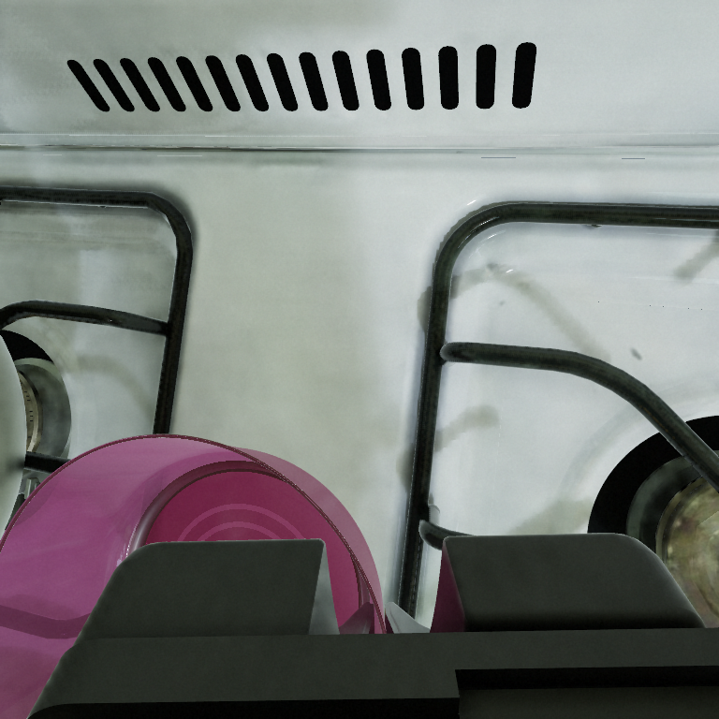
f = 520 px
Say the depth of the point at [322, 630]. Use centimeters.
4.9
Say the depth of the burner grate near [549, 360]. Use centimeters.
15.3
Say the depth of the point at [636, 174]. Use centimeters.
17.6
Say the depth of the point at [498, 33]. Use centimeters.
14.3
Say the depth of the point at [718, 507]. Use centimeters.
16.9
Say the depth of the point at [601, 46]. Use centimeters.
14.1
